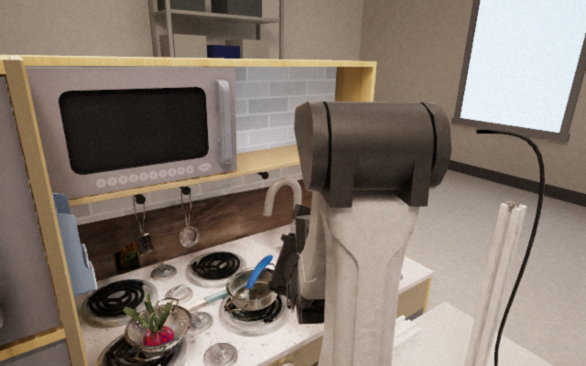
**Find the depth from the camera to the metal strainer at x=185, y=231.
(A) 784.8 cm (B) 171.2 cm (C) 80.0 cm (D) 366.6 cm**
(C) 80.0 cm

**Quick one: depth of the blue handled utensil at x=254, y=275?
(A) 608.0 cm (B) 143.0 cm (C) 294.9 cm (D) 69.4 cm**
(D) 69.4 cm

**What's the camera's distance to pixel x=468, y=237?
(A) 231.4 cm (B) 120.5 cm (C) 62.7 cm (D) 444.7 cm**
(A) 231.4 cm

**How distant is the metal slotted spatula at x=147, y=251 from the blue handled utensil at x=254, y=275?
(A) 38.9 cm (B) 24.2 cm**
(B) 24.2 cm

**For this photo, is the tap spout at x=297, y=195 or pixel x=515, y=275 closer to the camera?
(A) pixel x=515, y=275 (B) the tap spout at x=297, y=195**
(B) the tap spout at x=297, y=195

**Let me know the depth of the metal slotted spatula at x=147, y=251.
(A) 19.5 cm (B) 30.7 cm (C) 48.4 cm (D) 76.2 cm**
(D) 76.2 cm

